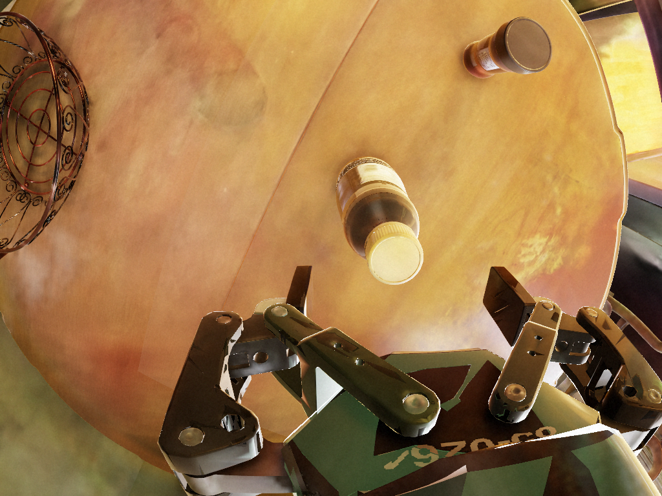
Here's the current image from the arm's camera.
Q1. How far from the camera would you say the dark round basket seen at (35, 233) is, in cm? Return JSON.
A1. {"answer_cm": 28.5}

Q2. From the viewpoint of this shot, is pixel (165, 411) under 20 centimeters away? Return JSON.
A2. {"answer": false}

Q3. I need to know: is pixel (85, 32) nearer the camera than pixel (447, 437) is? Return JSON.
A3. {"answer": false}

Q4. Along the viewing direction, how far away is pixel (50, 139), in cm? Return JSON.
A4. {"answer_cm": 35.7}

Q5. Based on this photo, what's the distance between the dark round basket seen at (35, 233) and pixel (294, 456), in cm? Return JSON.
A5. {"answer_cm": 39.6}

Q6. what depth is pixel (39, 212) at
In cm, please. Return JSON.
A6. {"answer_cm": 39.8}

